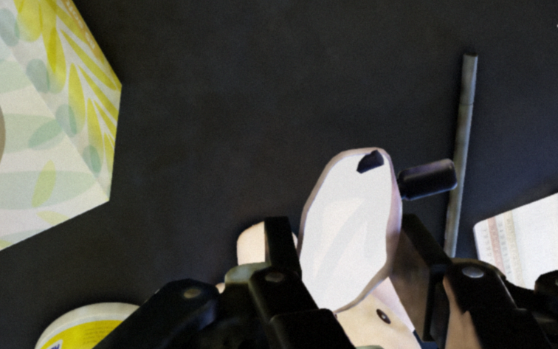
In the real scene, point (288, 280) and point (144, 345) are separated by 0.04 meters, point to point.
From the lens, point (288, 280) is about 0.13 meters away.
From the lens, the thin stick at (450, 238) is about 0.41 meters away.
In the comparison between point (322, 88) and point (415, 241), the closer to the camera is point (415, 241).
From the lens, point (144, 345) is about 0.10 meters away.
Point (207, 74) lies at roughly 0.33 meters from the camera.
